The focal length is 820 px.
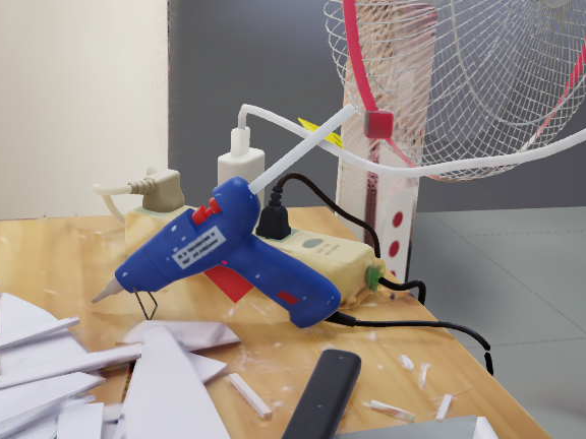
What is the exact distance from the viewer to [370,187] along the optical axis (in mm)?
877

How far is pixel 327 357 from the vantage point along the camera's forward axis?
45.4 cm

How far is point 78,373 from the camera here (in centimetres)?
43.1

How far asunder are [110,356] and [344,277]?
0.166 m

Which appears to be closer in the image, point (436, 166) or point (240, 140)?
point (436, 166)

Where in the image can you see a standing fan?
(412, 81)

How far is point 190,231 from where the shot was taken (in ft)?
1.628

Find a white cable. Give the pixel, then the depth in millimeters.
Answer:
[475,164], 450 millimeters

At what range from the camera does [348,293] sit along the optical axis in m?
0.550

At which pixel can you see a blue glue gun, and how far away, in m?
[236,208], 0.491 m

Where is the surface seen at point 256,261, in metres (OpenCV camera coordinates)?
(-0.022, 0.026, 0.502)

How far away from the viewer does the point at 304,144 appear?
0.489 meters

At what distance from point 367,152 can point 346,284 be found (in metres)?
0.344

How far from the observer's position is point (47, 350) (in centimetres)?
47.2

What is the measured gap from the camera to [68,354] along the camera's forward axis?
46.9 cm

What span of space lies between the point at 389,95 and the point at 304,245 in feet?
1.048

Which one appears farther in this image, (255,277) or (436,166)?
(255,277)

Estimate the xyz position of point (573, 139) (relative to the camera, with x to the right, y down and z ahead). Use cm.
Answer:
(14.3, -4.1, 41.7)

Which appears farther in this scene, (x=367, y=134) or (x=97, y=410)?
(x=367, y=134)

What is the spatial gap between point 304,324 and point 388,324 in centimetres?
5.7
